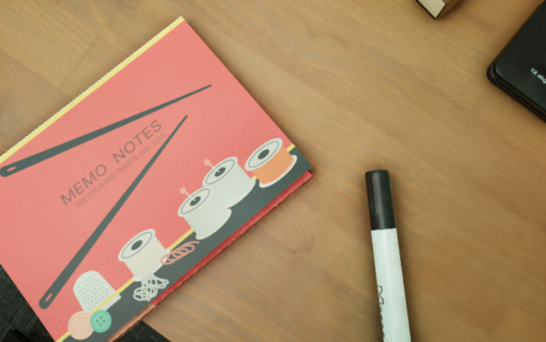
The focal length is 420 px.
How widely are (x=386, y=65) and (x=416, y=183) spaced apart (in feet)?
0.254

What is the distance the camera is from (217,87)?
0.261m

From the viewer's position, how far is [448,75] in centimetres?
27.0

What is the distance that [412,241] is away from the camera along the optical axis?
256mm

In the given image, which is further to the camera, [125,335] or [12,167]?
[125,335]

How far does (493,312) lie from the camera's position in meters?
0.249

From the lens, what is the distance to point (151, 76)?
0.265m

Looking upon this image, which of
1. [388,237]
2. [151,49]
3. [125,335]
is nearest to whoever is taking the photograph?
[388,237]

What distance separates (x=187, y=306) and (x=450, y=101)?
206 mm

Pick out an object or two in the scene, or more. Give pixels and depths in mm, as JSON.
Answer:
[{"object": "marker", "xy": [389, 254], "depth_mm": 240}, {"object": "red notebook", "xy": [111, 207], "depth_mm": 253}]

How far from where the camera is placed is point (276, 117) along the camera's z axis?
26.9 cm

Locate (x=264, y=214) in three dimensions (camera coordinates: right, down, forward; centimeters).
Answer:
(-0.5, 2.7, 25.8)

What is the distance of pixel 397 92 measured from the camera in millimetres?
269

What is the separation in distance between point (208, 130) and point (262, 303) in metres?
0.109

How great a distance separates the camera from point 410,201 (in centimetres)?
25.9

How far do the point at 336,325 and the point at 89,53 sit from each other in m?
0.233

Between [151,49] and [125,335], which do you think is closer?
[151,49]

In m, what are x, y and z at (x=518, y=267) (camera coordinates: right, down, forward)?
(0.146, 0.057, 0.252)
